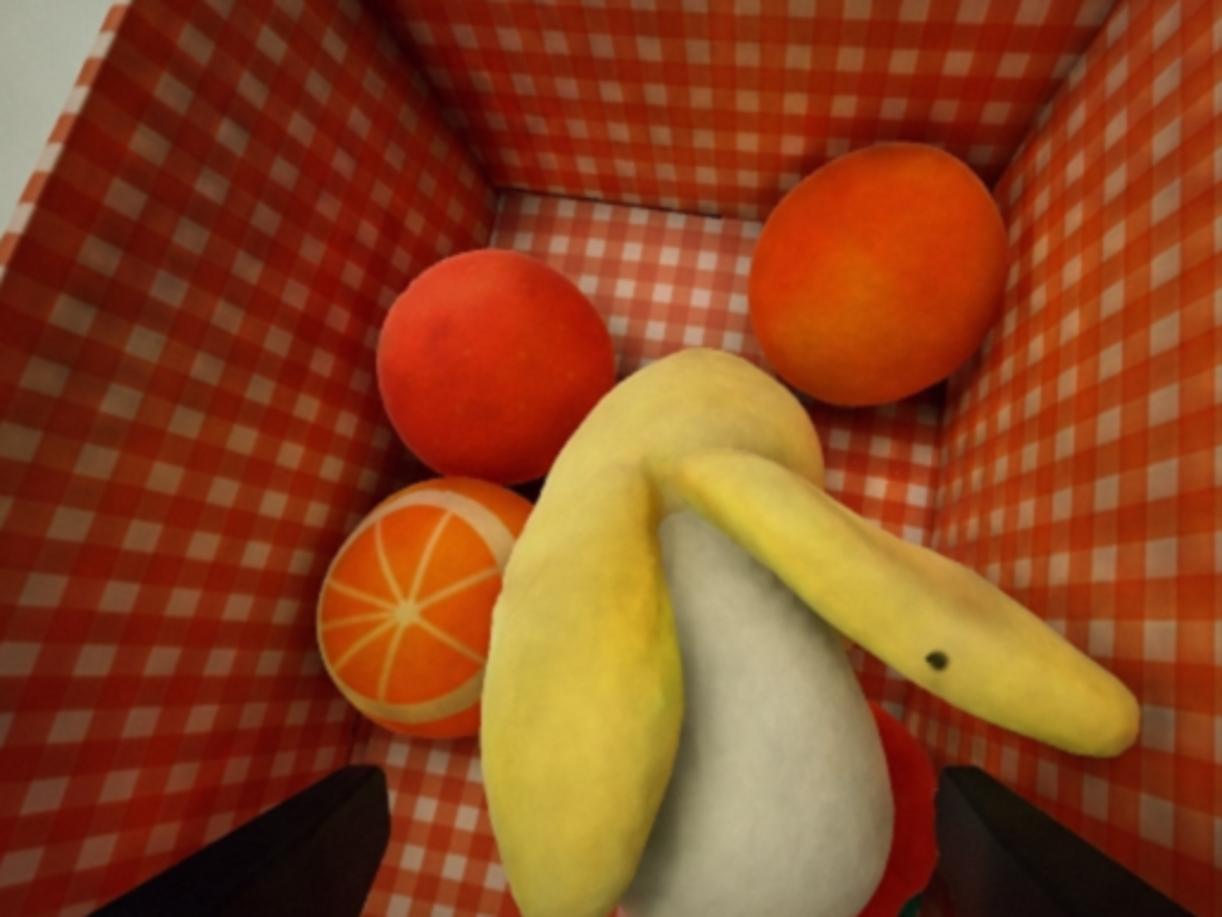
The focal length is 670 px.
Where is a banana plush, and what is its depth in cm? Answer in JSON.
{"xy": [622, 584], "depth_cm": 8.2}
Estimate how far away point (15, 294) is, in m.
0.10
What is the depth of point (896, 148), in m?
0.14
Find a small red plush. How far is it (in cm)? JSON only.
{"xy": [491, 389], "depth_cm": 13.5}
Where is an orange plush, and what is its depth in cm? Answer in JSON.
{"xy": [911, 222], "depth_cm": 13.0}
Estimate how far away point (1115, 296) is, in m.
0.11
